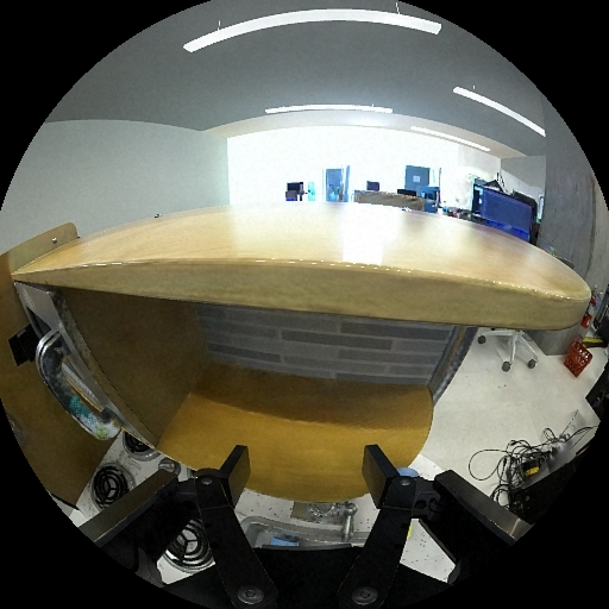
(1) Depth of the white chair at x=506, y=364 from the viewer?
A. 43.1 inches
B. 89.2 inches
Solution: A
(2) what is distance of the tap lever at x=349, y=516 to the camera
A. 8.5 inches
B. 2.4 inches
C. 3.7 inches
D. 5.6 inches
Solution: A
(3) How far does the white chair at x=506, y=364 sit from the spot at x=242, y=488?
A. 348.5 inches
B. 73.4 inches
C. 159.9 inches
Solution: B
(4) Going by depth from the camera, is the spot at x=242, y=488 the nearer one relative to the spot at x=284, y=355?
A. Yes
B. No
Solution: A
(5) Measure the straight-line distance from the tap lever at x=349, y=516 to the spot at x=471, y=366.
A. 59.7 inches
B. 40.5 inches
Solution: A
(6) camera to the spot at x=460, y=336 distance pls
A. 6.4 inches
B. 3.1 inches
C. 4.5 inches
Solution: A
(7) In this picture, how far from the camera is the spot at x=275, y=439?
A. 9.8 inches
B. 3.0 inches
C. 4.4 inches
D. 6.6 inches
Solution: D
